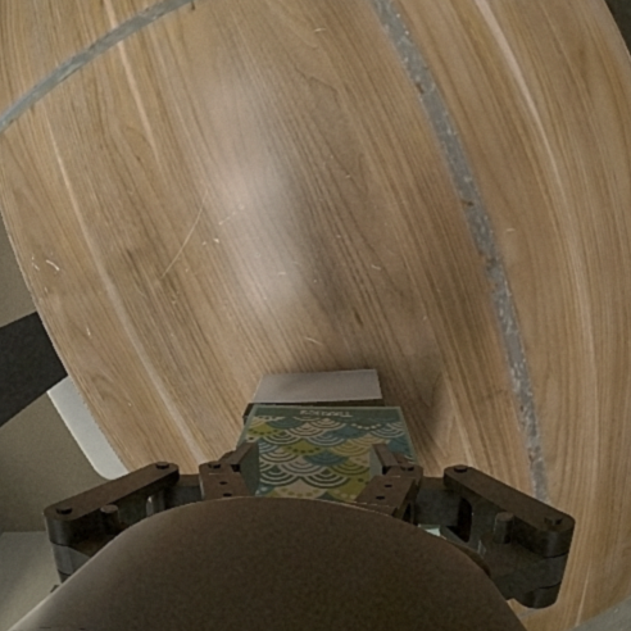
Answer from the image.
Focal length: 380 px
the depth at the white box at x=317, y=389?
330 millimetres
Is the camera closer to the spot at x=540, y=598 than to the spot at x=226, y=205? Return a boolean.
True
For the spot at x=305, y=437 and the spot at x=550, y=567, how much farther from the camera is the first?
173 millimetres
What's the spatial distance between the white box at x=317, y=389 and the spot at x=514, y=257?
221 millimetres
